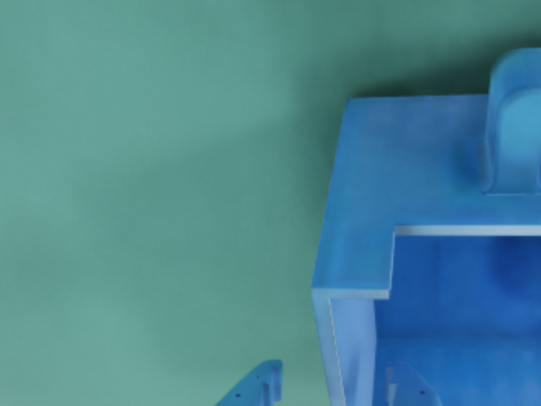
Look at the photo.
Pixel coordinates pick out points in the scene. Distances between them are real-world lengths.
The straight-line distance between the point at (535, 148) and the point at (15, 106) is 164 mm.
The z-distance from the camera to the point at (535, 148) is 147 mm.
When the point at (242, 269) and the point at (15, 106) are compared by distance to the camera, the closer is the point at (15, 106).
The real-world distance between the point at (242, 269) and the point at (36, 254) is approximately 84 mm.
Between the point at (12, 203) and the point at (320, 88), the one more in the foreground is the point at (320, 88).
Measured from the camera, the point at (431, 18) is 179 mm away.
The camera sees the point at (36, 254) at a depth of 273 mm.
